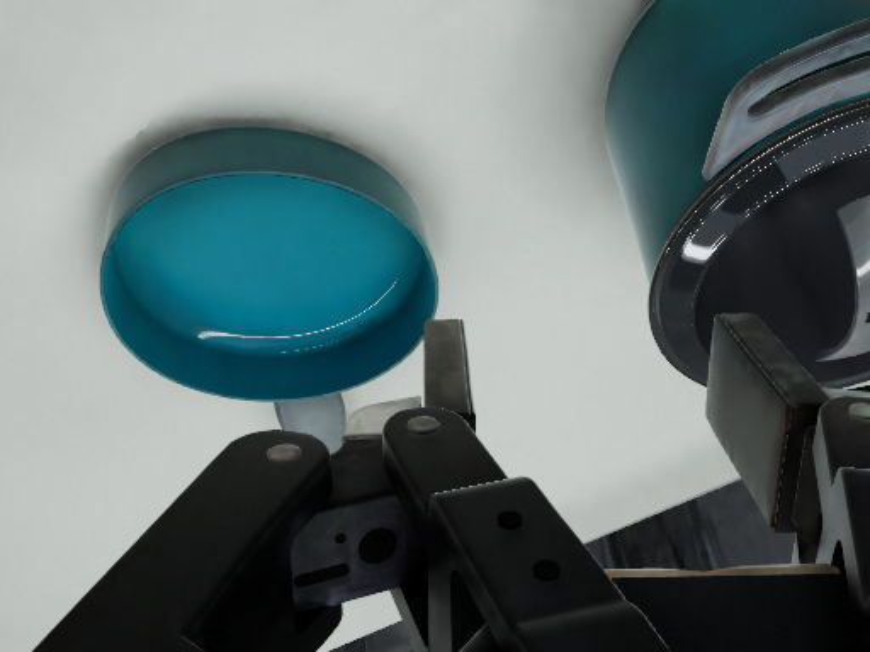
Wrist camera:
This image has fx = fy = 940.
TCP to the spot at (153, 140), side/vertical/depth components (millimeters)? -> 115 left, 10 up and 147 forward
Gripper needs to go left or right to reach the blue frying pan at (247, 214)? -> left
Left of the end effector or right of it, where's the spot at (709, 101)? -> right
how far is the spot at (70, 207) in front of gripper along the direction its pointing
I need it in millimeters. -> 156
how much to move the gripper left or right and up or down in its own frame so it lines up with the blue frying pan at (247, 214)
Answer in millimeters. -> 89 left and 19 down
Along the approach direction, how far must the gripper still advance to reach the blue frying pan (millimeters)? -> 160
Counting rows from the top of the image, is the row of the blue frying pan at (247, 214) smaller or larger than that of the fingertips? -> smaller
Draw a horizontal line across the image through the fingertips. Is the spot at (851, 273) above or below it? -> above
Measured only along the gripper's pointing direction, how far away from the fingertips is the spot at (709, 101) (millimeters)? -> 89
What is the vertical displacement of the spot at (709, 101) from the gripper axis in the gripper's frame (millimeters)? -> 32 up
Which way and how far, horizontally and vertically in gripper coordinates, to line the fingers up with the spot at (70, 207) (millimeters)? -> 148 left and 15 down
